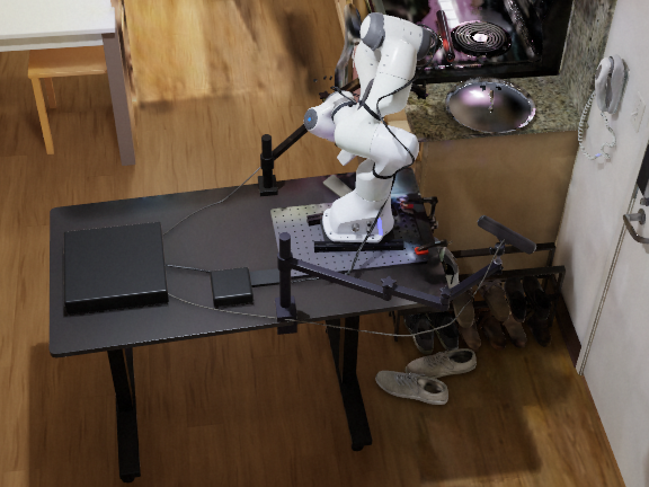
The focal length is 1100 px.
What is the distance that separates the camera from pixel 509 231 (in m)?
2.999

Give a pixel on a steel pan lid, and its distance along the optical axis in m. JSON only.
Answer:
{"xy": [505, 107], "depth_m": 3.838}

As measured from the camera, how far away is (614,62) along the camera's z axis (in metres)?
3.407

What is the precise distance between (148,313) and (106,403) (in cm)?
88.3

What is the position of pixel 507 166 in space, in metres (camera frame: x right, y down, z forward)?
(0.661, -0.279, 3.957)

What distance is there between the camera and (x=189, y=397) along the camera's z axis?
13.242ft

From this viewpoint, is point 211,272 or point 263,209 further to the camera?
point 263,209

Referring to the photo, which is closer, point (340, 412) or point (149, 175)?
point (340, 412)

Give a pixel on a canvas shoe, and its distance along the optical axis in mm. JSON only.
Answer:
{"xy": [450, 362], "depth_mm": 4086}

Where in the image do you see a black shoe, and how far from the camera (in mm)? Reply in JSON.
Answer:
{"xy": [516, 304], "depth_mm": 4126}

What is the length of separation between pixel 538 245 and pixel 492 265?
1165 mm

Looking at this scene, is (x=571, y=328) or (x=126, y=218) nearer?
(x=126, y=218)

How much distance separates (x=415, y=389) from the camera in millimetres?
4010

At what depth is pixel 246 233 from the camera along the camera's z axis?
350.0 centimetres

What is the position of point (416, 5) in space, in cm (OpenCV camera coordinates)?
(35.3, -91.6, 422.0)

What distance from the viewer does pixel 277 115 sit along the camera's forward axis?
5185mm

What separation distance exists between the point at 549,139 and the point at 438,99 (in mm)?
416

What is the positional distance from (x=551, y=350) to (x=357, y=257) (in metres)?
1.170

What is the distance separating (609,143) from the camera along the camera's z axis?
3594mm

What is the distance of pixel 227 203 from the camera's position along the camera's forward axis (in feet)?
11.801
